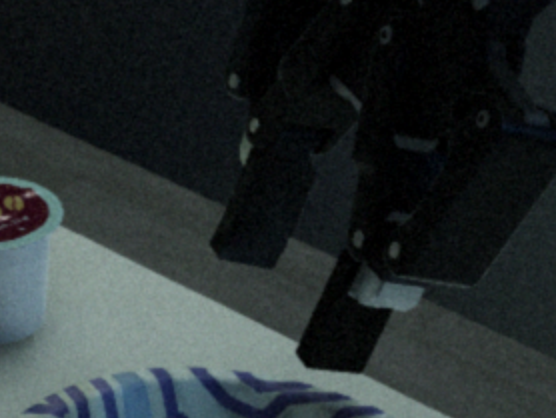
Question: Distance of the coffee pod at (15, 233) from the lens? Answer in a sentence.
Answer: That's 0.852m.

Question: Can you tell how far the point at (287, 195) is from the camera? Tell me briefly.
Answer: 0.744m from the camera.

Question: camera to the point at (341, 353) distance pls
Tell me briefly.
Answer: 0.703m from the camera.

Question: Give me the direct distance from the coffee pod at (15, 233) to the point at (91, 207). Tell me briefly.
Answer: 1.796m

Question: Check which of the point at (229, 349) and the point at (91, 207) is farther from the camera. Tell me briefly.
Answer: The point at (91, 207), I'd say.

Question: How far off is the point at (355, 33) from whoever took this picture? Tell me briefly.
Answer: 0.703m.

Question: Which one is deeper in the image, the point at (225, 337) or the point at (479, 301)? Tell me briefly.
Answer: Farther: the point at (479, 301)

